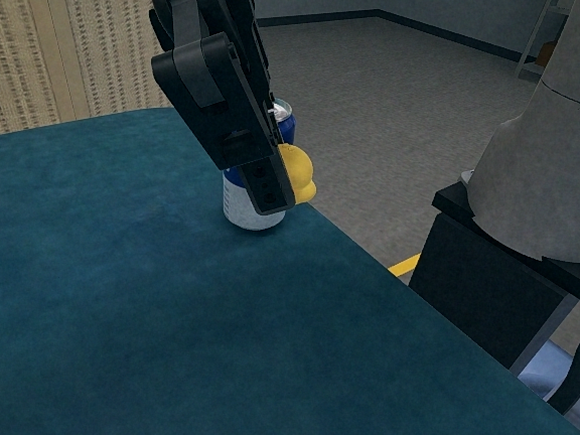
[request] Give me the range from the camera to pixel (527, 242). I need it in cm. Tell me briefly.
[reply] Depth: 39.6 centimeters.
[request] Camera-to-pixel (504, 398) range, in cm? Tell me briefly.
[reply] Close to 29.2 centimeters.
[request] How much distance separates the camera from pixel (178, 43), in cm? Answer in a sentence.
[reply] I'd say 12.8 centimeters.
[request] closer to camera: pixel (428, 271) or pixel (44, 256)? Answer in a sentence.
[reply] Pixel (44, 256) is closer to the camera.
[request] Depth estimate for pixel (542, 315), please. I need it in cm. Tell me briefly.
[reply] 40.1 centimeters or so.
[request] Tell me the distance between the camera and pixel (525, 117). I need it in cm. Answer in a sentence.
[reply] Pixel (525, 117) sits about 39.1 centimeters away.
